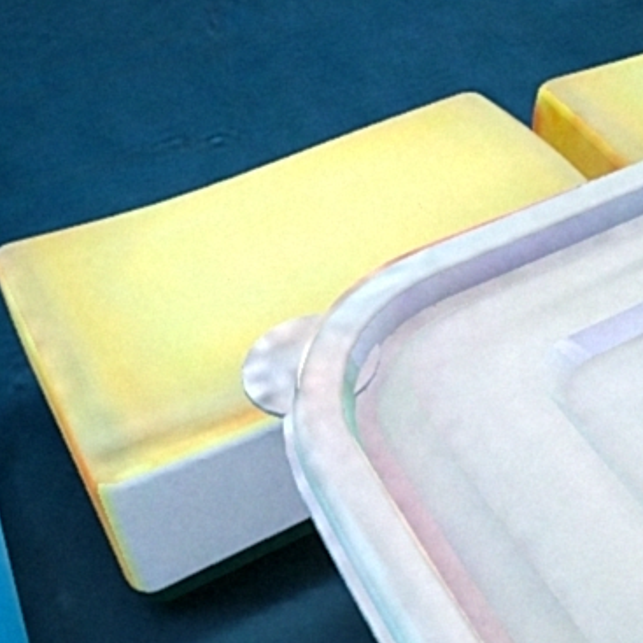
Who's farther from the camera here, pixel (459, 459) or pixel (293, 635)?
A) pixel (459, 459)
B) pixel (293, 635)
B) pixel (293, 635)
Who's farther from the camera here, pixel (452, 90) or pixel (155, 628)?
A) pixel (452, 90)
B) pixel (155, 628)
A) pixel (452, 90)
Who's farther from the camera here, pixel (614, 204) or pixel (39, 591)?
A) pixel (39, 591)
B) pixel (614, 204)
A) pixel (39, 591)
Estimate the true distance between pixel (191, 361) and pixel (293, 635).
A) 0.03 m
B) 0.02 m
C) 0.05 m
C) 0.05 m
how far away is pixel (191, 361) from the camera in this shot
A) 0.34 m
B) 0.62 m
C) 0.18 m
C) 0.18 m
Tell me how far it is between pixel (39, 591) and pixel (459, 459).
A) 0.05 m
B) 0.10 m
B) 0.10 m
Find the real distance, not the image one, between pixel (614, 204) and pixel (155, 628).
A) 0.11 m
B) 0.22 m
A) 0.11 m
